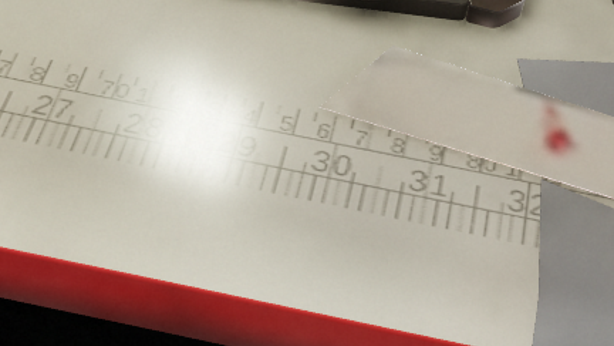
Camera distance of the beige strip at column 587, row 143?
22.0 cm
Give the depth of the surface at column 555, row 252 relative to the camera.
20.6 cm
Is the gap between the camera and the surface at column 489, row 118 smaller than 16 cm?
no
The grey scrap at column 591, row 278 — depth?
20.3 cm
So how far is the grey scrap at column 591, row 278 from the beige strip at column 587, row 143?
3.7 cm
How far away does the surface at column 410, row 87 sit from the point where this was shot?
22.9 cm
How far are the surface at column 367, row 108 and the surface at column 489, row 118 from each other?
3.2 cm
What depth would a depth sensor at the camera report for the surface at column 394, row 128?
22.3 cm
